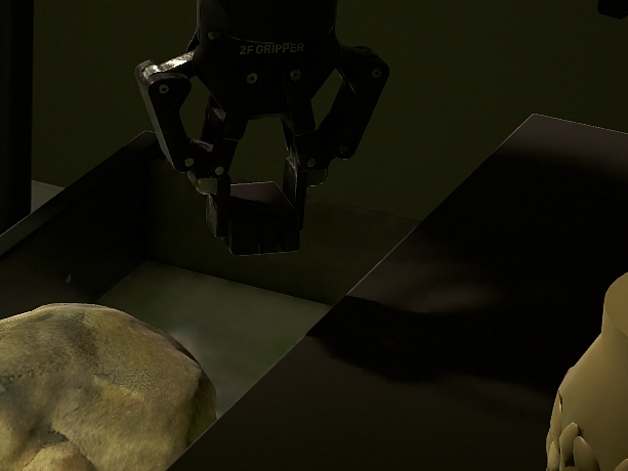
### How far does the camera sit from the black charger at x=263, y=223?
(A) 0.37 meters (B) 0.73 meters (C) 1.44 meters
C

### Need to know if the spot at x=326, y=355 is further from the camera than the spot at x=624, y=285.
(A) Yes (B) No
A

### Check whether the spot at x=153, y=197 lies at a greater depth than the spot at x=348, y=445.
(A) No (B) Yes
B

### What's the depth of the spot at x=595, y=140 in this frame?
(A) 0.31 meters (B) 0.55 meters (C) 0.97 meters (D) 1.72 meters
D

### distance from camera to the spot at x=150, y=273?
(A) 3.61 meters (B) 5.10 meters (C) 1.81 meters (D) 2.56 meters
C

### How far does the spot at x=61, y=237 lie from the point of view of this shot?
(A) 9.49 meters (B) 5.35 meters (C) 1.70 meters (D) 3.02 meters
C

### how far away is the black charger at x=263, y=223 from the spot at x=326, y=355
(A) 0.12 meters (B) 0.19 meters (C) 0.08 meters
C

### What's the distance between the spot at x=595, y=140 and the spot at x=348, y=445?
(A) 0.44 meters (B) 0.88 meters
A

